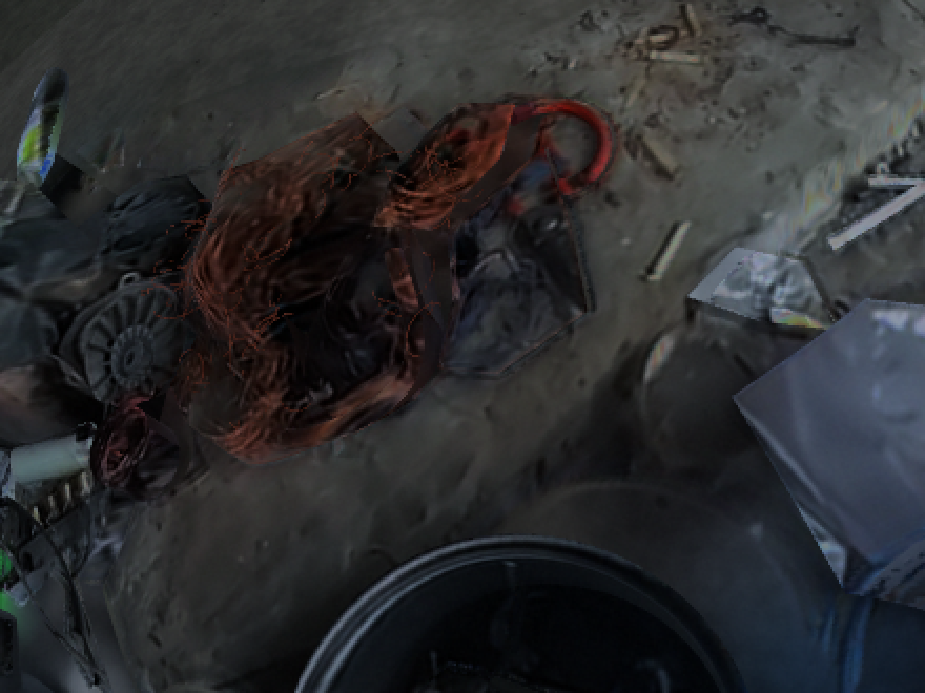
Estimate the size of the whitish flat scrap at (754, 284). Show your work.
Real size: about 6.5 cm
Edge pixels: (708, 273), (823, 302)
Size in pixels = sqrt((823 - 708)^2 + (302 - 273)^2) = 119 px
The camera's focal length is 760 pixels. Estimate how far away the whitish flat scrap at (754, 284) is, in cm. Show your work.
Distance = focal length * real size / size in pixels = 760 * 6.5 / 119 = 41.5 cm
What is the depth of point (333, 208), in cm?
42.1
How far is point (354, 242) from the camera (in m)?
0.443
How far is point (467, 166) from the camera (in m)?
0.427
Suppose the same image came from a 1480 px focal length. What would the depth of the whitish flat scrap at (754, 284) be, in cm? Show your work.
Distance = focal length * real size / size in pixels = 1480 * 6.5 / 119 = 80.8 cm
